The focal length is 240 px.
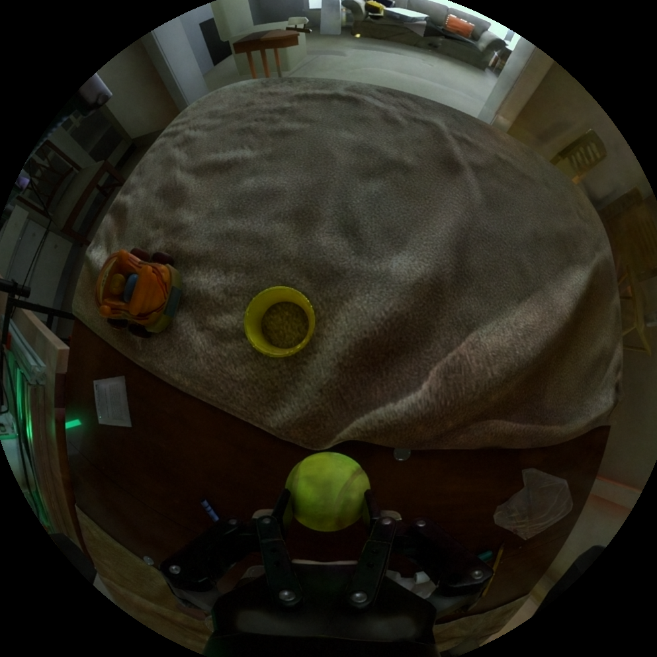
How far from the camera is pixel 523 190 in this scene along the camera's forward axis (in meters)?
0.258

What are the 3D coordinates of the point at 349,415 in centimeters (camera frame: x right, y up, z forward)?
(1.8, -7.6, 20.1)

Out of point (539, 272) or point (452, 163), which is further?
point (452, 163)

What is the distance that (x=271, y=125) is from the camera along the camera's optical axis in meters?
0.270

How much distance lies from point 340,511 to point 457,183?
37.9cm

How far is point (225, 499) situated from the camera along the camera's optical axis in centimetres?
20.8

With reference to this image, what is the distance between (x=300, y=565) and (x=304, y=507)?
0.058 m

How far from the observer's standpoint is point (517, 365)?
18.5 cm

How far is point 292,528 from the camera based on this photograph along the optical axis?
0.668 ft

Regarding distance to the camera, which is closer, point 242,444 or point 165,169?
point 242,444

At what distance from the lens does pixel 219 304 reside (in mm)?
227

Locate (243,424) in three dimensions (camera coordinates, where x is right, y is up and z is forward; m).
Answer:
(-0.086, -0.097, 0.221)

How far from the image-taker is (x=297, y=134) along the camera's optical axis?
26.4cm

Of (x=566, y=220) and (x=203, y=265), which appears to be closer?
(x=203, y=265)

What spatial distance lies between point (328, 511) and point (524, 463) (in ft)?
0.926

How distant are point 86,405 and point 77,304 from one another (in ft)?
0.513

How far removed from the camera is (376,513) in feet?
0.364
